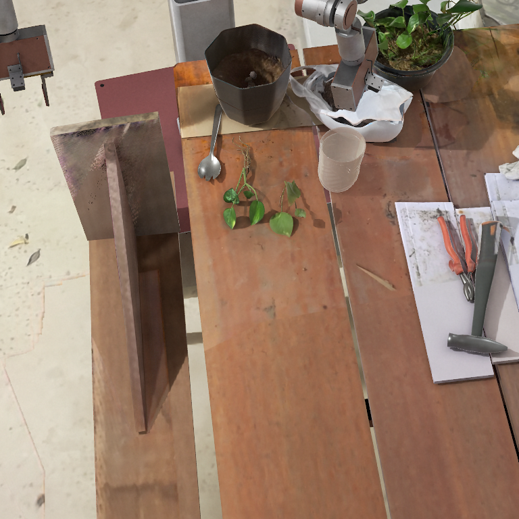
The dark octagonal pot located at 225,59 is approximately 0.6 ft in width.
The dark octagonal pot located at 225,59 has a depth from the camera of 8.7 ft.
